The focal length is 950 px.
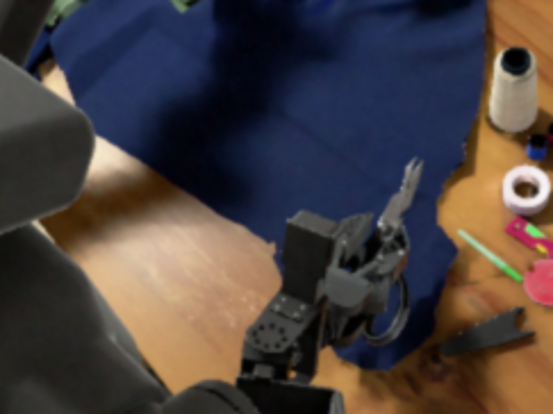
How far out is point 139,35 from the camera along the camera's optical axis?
130.4 centimetres

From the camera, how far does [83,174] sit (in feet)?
2.021

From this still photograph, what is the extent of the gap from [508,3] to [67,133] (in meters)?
0.794

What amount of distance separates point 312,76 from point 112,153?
0.910ft

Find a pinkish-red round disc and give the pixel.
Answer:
(545, 292)

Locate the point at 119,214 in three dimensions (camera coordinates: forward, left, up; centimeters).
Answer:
(120.0, 19.5, -0.9)

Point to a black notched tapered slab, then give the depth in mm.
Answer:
[479, 333], 1041 mm

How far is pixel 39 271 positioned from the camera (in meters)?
0.622

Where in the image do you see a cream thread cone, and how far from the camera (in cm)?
(504, 105), 108.9 cm

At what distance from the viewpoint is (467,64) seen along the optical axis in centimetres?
118.1

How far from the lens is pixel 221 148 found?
1207 mm

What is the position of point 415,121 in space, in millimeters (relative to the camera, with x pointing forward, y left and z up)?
(1162, -172, 106)

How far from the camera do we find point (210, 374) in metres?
1.093

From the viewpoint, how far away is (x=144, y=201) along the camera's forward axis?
3.941 feet

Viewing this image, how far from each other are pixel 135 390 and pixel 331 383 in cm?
48.5

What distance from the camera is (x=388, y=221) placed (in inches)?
40.39

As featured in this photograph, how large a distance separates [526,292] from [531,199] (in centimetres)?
10.8
